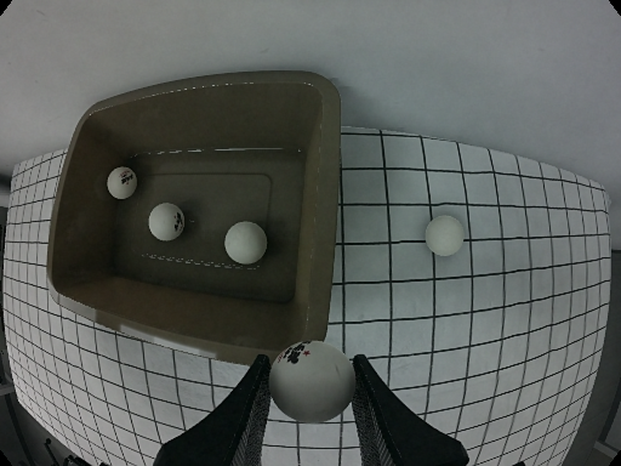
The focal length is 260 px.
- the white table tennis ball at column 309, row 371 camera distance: 91 mm.
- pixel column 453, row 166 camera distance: 260 mm.
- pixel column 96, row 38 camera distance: 120 mm.
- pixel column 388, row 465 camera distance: 50 mm.
